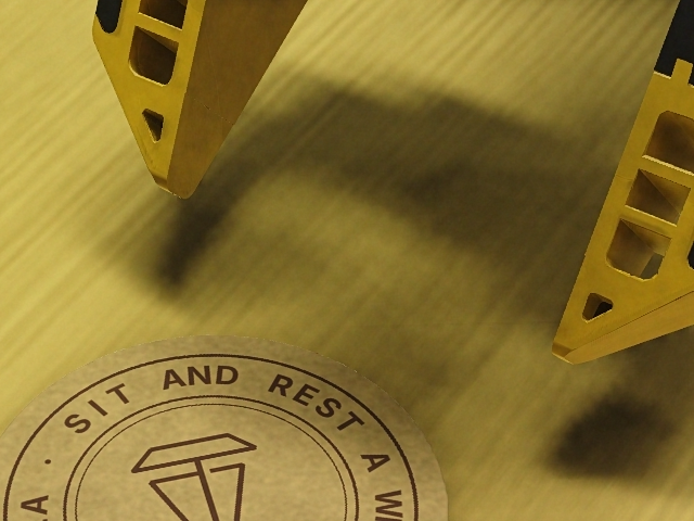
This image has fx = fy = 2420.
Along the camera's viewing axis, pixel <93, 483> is 49.5 cm out.
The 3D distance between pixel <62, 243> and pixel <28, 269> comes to 1.1 cm.
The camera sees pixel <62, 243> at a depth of 55.4 cm.
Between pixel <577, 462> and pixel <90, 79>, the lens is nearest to pixel <577, 462>.
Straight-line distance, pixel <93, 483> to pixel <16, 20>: 16.2 cm.
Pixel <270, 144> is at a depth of 57.9 cm.
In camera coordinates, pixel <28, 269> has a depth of 54.7 cm.
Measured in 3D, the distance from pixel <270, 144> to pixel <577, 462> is 12.0 cm.
